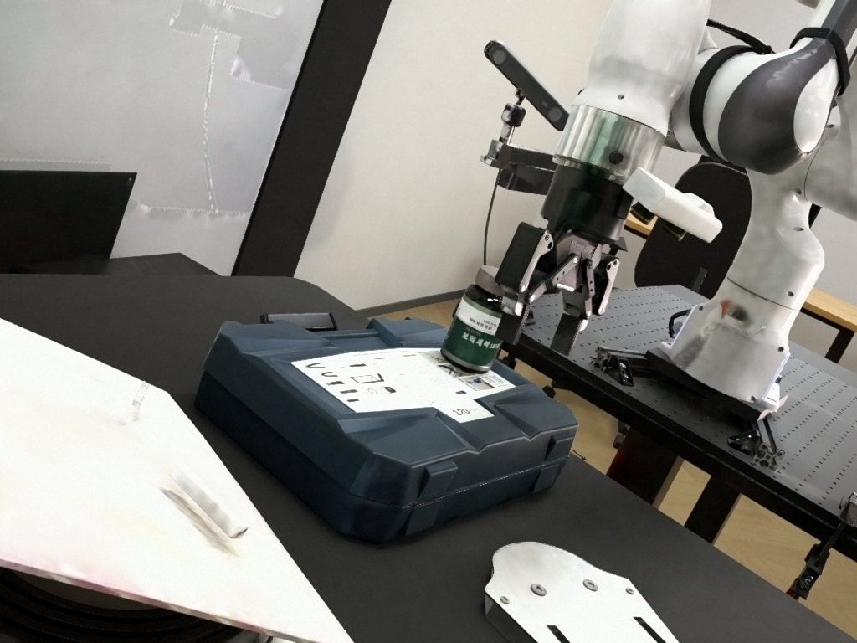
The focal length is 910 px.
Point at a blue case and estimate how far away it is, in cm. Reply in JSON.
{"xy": [366, 458], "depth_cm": 78.2}
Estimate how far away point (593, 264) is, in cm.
84.2
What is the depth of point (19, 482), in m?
0.37
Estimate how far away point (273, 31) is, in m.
2.41
